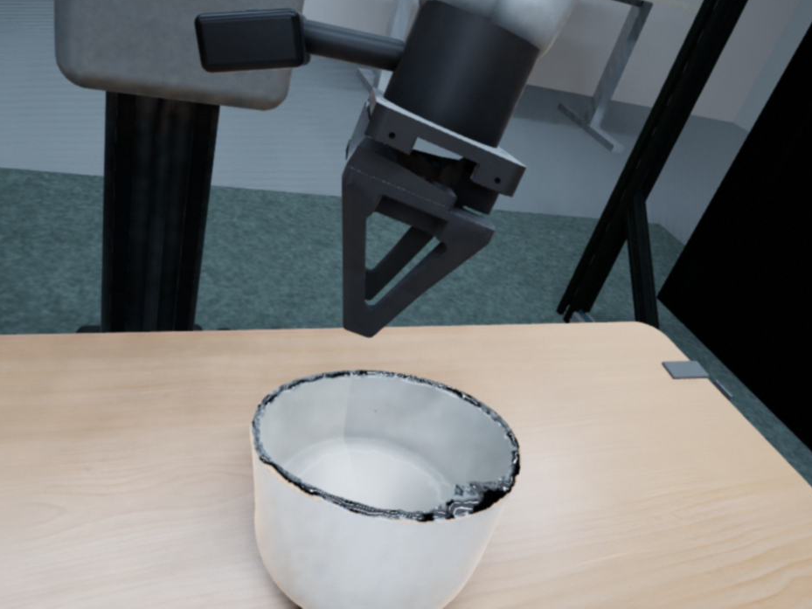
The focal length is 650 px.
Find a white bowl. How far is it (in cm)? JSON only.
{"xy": [420, 501], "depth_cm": 36.7}
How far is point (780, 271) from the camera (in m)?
1.677
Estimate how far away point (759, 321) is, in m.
1.729
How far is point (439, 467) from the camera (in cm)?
38.4
